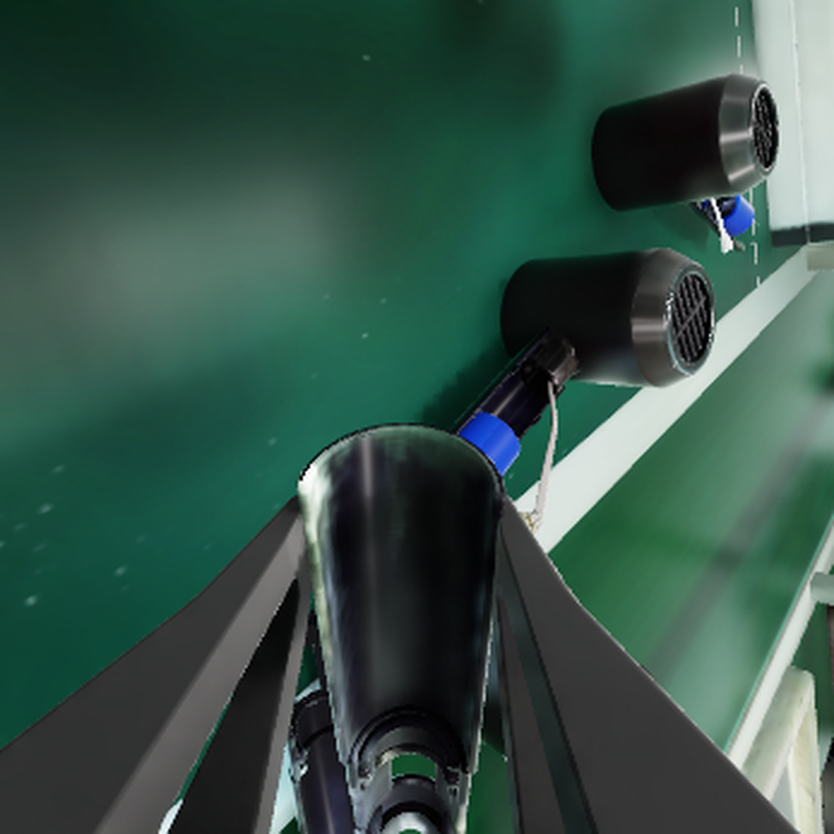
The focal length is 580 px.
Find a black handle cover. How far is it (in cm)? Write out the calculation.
Position in the image: (417, 553)
Endpoints: (320, 632), (489, 645)
Size in the image = √((489 − 320)² + (645 − 632)²) = 169 px
Real size ≈ 3.5 cm
Distance from the camera = focal length × real size ÷ size in the image = 580 × 3.5 ÷ 169 = 12.0 cm
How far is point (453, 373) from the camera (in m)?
0.315
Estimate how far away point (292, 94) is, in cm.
24.3
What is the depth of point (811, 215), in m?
0.632
